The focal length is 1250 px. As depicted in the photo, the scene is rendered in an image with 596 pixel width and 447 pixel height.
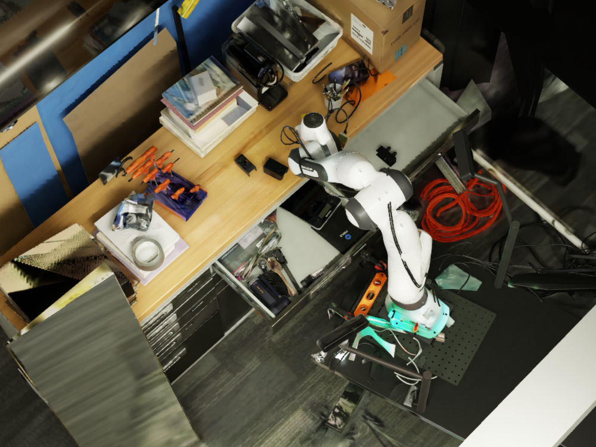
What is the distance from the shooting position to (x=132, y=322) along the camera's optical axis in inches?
163.59

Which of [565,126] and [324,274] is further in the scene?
[565,126]

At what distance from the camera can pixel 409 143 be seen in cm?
471.5

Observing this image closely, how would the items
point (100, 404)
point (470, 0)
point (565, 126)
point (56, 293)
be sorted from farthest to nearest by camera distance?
point (565, 126) > point (470, 0) > point (100, 404) > point (56, 293)

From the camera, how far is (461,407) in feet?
13.891

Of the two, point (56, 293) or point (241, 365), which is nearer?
point (56, 293)

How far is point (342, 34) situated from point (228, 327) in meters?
1.273

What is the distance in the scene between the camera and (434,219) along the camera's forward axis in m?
5.444

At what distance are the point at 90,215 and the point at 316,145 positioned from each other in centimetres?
88.8

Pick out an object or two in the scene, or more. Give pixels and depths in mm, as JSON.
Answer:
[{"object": "paperback", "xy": [107, 244], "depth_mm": 4347}, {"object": "spirit level", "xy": [363, 303], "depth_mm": 4379}, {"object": "black rectangular block", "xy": [271, 165], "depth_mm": 4462}, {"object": "open drawer", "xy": [310, 248], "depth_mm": 4532}]

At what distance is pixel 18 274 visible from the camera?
13.556ft

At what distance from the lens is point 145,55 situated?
15.379ft

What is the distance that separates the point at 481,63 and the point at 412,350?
1735 millimetres

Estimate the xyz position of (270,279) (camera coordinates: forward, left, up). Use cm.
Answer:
(447.3, 9.9, -19.9)

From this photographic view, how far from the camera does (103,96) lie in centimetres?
467.1

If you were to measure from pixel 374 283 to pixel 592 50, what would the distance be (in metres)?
1.364

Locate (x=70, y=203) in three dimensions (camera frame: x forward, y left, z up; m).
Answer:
(4.461, 0.810, 0.072)

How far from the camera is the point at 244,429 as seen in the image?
199.21 inches
